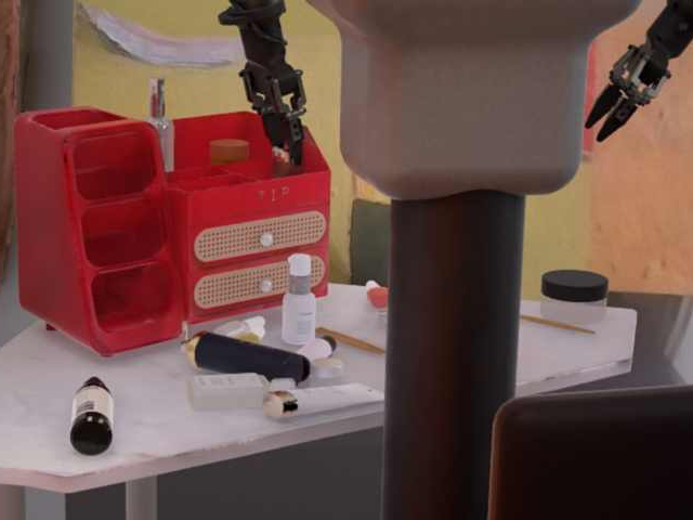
Of the translucent bottle at (229, 390) and the spot at pixel (104, 308), which has the smaller depth?
the translucent bottle at (229, 390)

For this image, is the camera closer to the white tube at (356, 394) or not, when compared with the round jar at (598, 313)?
yep

whether the small white bottle at (300, 307) is farther from the viewer than the spot at pixel (652, 483)
yep

Distance of the round jar at (598, 313) relative to the black bottle at (100, 405)?
Approximately 2.3 ft.

From where this photo was taken, how far away is the black bottle at (100, 405)?
Depth: 5.3 ft.

Find the depth of the spot at pixel (263, 196).
The camera is 6.4 ft from the spot at pixel (263, 196).

what's the real distance the white tube at (356, 394) to the translucent bottle at (229, 390)
About 0.4 ft apart.

